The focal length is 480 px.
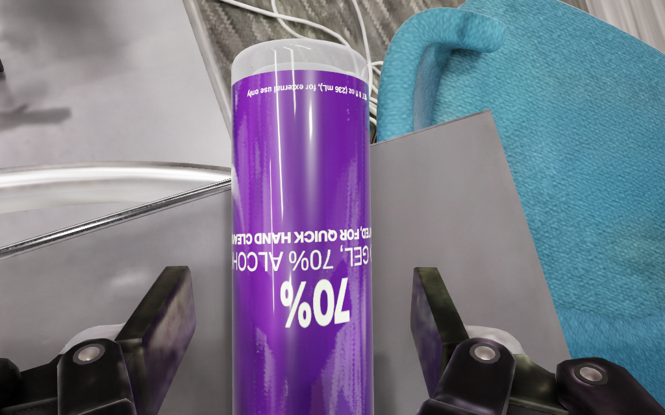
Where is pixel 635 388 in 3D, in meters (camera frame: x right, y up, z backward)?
(0.055, -0.033, -0.088)

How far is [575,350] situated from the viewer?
67.7 centimetres

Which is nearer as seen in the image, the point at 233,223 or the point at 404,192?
the point at 233,223

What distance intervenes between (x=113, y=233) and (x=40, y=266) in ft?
0.085

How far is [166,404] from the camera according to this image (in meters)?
0.176

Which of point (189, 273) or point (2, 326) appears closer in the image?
point (189, 273)

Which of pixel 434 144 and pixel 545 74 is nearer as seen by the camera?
pixel 434 144

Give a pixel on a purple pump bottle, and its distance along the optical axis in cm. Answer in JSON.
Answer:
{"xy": [278, 348], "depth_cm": 14.2}

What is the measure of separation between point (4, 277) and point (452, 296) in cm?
16.8

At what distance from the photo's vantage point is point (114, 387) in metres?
0.088

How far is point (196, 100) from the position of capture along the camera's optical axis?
3.355 ft

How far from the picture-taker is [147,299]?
122mm

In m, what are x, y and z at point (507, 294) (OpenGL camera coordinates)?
(0.076, -0.038, -0.210)

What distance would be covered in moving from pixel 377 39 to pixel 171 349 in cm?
109.6

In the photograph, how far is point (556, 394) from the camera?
0.309 feet

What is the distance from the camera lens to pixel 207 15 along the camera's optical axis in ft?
3.396

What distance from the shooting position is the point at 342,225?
0.481 feet

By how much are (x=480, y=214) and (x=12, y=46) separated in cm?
105.7
